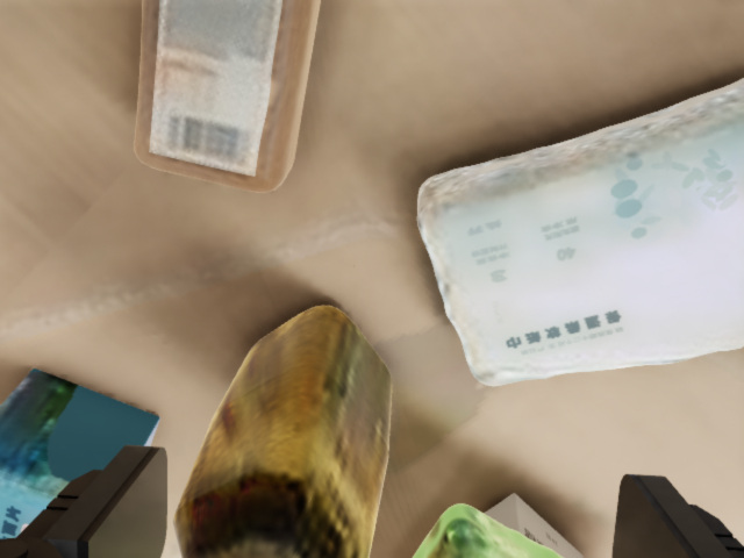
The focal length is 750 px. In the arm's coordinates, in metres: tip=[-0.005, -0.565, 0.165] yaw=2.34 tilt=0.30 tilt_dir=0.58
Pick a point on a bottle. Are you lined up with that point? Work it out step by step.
Bottle: pixel (301, 485)
Where the gripper would land: (422, 176)
Gap right in the image: about -0.032 m
Gap up in the image: about -0.069 m
Image right, in the arm's axes = (cos(yaw), sin(yaw)) = (cos(2.34), sin(2.34)) = (-0.696, 0.718)
Image up, in the arm's axes = (-sin(yaw), cos(yaw)) = (-0.718, -0.696)
Move = gap right * image right + gap up * image up = -0.032 * (-0.696, 0.718) + (-0.069) * (-0.718, -0.696) = (0.072, 0.025) m
Target = tip + move = (-0.005, -0.565) + (0.072, 0.025) = (0.067, -0.540) m
Distance to move = sqrt(0.072^2 + 0.025^2) = 0.076 m
Lined up (within 0.02 m)? 0.076 >= 0.02, so no
